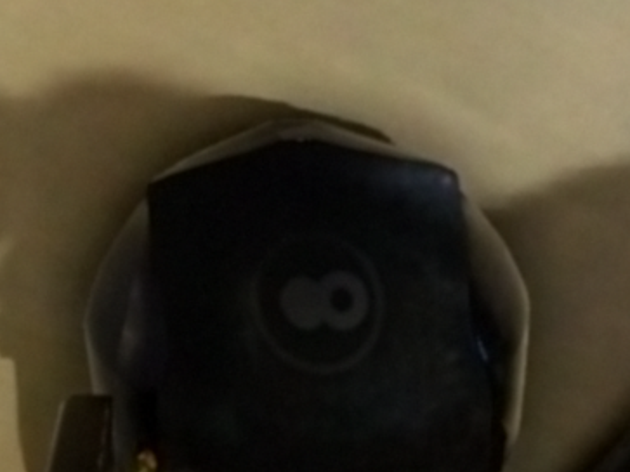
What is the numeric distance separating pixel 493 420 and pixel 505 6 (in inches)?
2.36

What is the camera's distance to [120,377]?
15.8cm

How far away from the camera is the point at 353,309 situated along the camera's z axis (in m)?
0.15

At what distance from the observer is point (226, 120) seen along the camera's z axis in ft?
0.55

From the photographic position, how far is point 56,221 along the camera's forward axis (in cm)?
17.3

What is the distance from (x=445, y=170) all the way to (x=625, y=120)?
3.4 centimetres

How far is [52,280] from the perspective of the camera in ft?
0.58

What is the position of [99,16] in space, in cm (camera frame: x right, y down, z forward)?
(-3.1, -3.2, 15.8)

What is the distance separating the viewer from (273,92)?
0.17 meters

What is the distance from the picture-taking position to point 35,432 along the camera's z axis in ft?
0.63

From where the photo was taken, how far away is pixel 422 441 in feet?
0.50

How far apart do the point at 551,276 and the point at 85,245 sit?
7.7 cm

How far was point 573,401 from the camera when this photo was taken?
20.1 cm

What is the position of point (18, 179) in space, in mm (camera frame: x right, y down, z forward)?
(-46, -9, 169)

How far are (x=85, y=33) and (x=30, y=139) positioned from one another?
1.9 centimetres

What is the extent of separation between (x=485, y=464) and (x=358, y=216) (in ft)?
0.13

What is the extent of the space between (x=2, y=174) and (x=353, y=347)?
62 millimetres

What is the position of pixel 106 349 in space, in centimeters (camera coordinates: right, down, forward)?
(-3.0, 1.7, 16.1)
